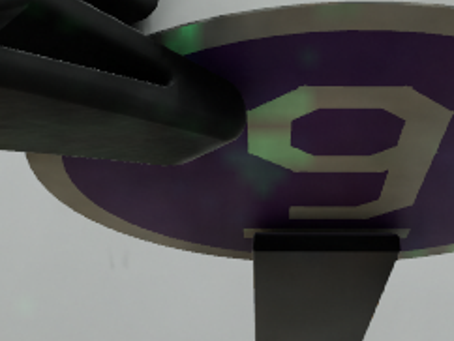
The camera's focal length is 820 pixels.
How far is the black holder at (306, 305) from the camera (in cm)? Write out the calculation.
Actual size ≈ 1.7 cm
Edges: (253, 305), (378, 305)
Size in pixels = 378 - 253 = 125 px
Depth = focal length × actual size / size in pixels = 820 × 1.7 / 125 = 11.2 cm
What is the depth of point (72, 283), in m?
0.514
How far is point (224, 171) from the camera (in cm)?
8.3
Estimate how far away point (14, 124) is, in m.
0.056
